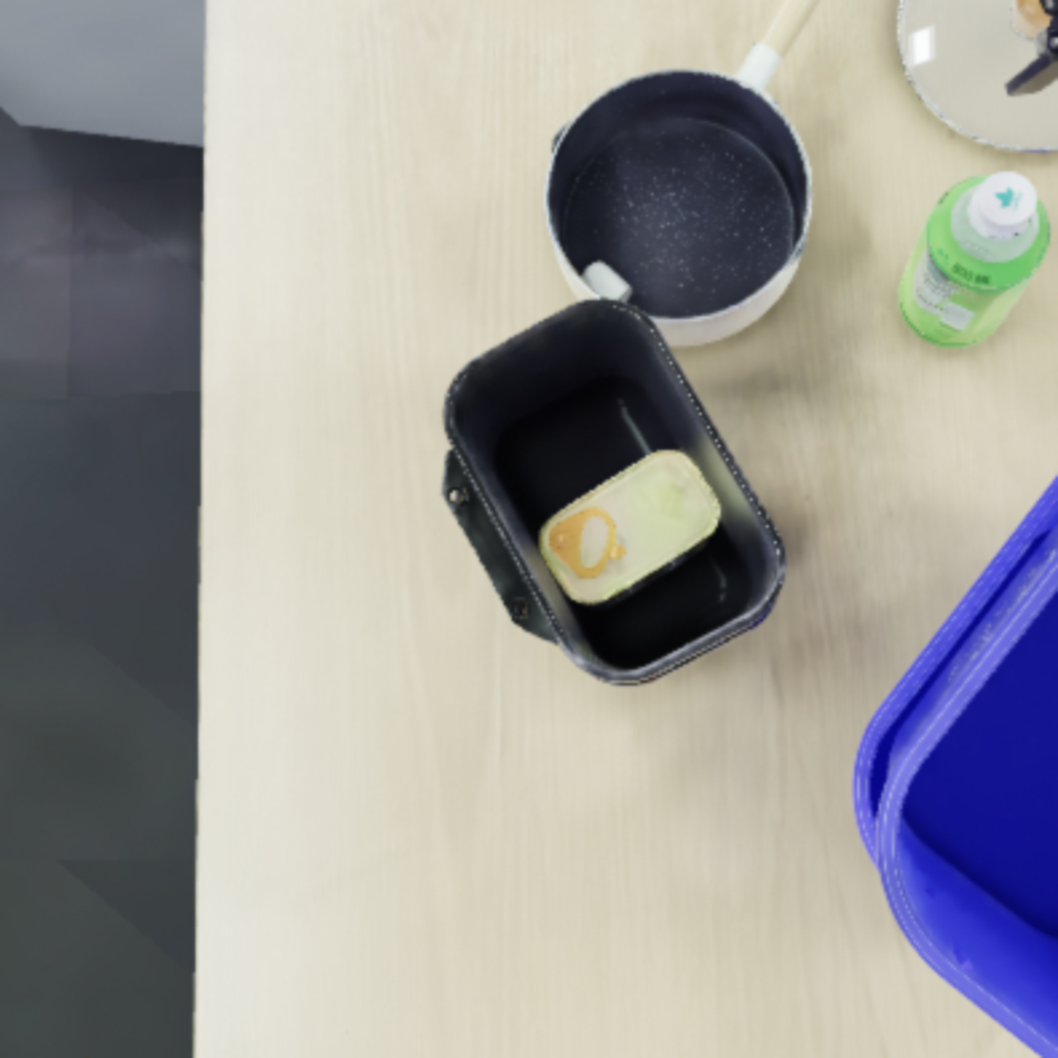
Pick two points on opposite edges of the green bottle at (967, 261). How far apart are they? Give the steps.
Actual span ≈ 6.4 cm
Edges: (919, 237), (1022, 289)
Span in the image = sqrt((1022 - 919)^2 + (289 - 237)^2) = 115 px
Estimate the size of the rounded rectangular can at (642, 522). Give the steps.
Actual span ≈ 10.1 cm
Edges: (556, 578), (707, 482)
Span in the image = sqrt((707 - 556)^2 + (578 - 482)^2) = 179 px
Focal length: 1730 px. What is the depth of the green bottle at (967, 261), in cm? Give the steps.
Distance from the camera = focal length * actual span / span in the image = 1730 * 6.4 / 115 = 96.3 cm
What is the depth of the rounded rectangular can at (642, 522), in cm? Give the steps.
Distance from the camera = focal length * actual span / span in the image = 1730 * 10.1 / 179 = 97.6 cm
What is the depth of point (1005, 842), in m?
0.91
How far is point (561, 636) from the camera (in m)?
0.89
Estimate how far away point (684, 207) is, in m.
1.14
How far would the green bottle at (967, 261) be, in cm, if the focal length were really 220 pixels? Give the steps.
Distance from the camera = focal length * actual span / span in the image = 220 * 6.4 / 115 = 12.2 cm
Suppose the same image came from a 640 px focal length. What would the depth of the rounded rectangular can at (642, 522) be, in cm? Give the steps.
Distance from the camera = focal length * actual span / span in the image = 640 * 10.1 / 179 = 36.1 cm
